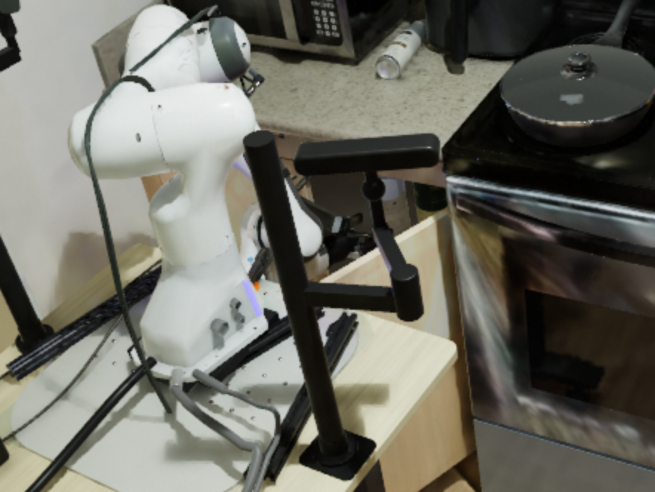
[request] Tell me the distance from the viewpoint to the fryer basket @ 528,5. Measure in feet.
[reply] 6.9
[request] Depth reading at the oven door @ 559,346 (feet)?
[reply] 6.4
[request] What's the distance to pixel 344,212 from the camera position (feet)?
[reply] 8.3
[request] is pixel 421,411 closer than 11 ft to the camera
[reply] Yep
[request] Give the depth of pixel 117,469 relative to the camera. Measure in feet.
[reply] 5.0
[request] Pixel 205,292 — depth (feet)?
[reply] 5.3
[request] Give me the range from the camera to pixel 251,343. Measure in feet.
[reply] 5.4
